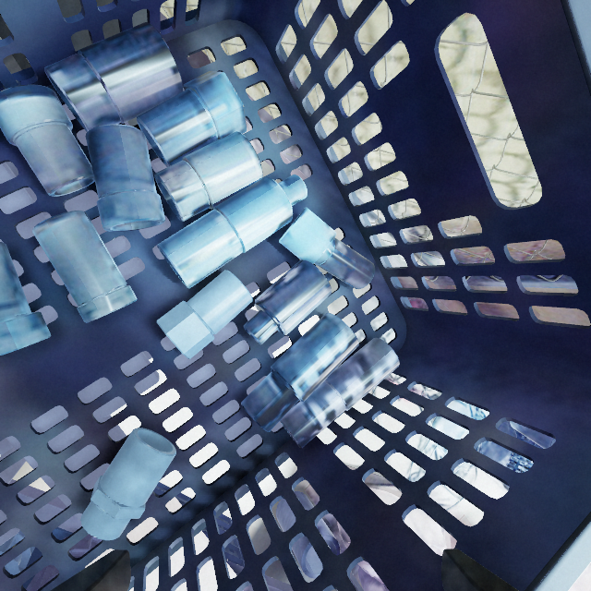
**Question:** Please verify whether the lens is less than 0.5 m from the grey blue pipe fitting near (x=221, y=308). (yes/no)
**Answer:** yes

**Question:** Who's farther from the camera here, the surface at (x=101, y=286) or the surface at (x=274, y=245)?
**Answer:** the surface at (x=274, y=245)

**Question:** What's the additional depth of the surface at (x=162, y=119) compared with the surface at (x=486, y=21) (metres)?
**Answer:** ~0.065 m

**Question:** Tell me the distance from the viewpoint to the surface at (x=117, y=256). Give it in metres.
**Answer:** ~0.227 m

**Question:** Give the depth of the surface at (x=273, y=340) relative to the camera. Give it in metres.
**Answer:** ~0.266 m

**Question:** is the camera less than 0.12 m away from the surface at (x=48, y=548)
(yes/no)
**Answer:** no

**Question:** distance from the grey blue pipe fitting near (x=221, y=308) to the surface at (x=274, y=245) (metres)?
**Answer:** ~0.068 m

